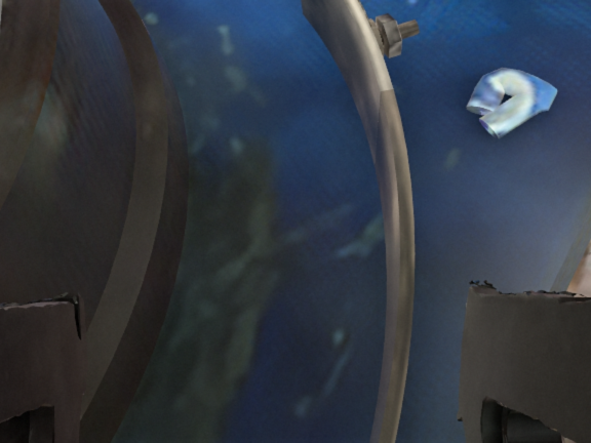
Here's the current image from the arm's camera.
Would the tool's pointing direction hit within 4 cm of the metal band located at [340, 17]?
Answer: Yes.
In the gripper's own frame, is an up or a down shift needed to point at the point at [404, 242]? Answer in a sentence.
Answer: In the gripper's own frame, the vertical direction toward the point at [404, 242] is down.
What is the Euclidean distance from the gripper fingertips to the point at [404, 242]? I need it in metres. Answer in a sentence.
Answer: The distance separating the point at [404, 242] from the fingertips is 0.070 m.
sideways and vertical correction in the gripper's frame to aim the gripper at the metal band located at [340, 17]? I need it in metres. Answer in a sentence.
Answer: To center the metal band located at [340, 17] on the tool axis, the gripper moves 0.014 m right and 0.024 m up.
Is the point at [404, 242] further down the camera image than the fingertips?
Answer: No.
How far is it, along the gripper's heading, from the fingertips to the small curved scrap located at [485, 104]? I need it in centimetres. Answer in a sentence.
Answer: To be level with the small curved scrap located at [485, 104], the gripper must still advance 12.9 cm.
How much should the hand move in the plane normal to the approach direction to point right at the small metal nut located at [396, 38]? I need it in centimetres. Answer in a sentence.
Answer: The sideways and vertical offset from the gripper's axis to the small metal nut located at [396, 38] is 2.6 cm right and 2.0 cm up.
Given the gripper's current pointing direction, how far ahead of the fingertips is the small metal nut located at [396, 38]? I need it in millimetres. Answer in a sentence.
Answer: Depth-wise, along the approach, the small metal nut located at [396, 38] lies in front of the fingers by 113 mm.
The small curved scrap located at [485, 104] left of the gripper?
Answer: No.
